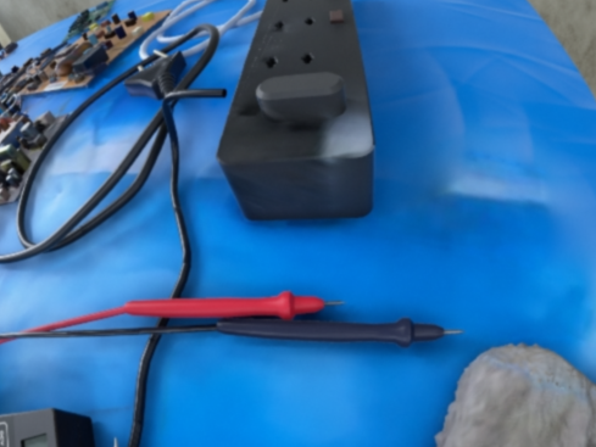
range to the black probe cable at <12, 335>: 12.4 centimetres.
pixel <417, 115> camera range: 19.2 centimetres.
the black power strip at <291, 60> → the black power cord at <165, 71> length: 12.3 centimetres.
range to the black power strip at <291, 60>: 17.2 centimetres.
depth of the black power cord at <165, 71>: 24.1 centimetres.
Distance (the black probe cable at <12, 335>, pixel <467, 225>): 21.9 centimetres.
